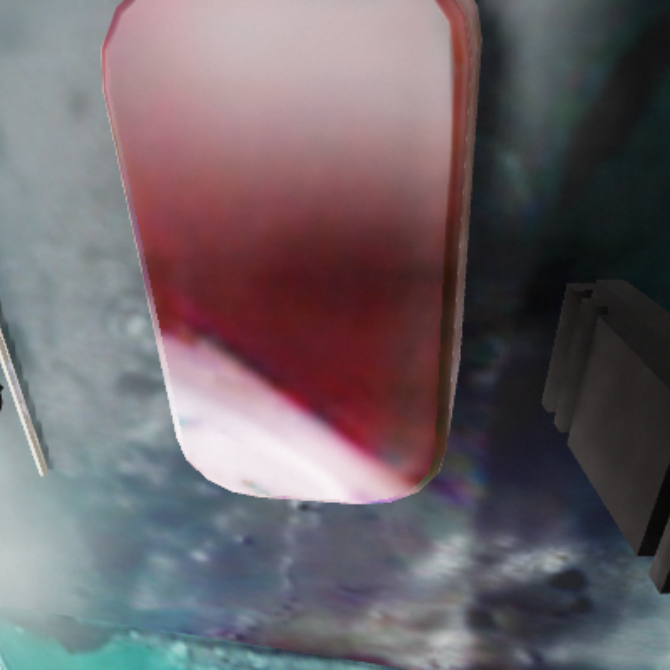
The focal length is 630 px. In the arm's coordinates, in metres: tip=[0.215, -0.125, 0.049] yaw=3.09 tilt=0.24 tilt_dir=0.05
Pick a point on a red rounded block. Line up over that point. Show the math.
Red rounded block: at (305, 362)
Spot straight below the gripper: (315, 285)
Offset right in the image ≈ -0.001 m
Offset up in the image ≈ -0.013 m
Image right, in the arm's axes = (cos(yaw), sin(yaw)) = (cos(3.09), sin(3.09)) = (-0.999, 0.052)
Image up, in the arm's axes = (-sin(yaw), cos(yaw)) = (-0.052, -0.999)
Move = offset right * image right + offset up * image up = -0.001 * (-0.999, 0.052) + (-0.013) * (-0.052, -0.999) = (0.002, 0.013) m
New position = tip + move = (0.215, -0.125) + (0.002, 0.013) = (0.217, -0.112) m
Length of the move = sqrt(0.002^2 + 0.013^2) = 0.013 m
Lined up already (within 0.02 m)? 0.013 < 0.02, so yes
